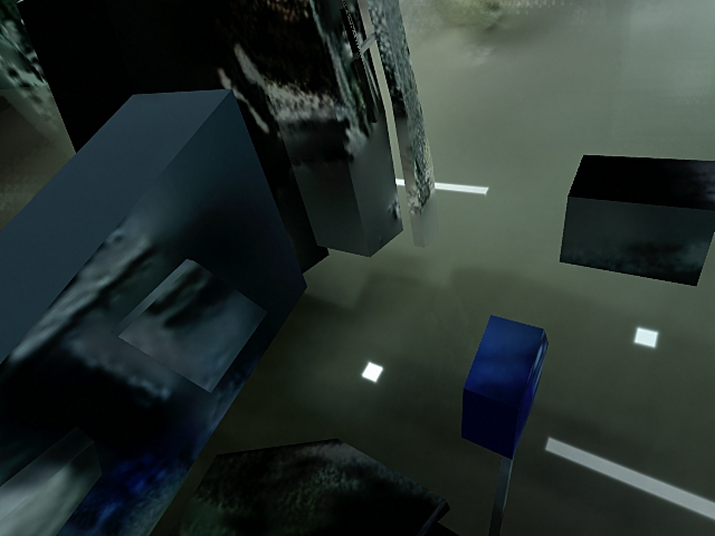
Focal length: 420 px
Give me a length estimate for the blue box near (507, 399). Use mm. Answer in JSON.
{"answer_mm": 151}
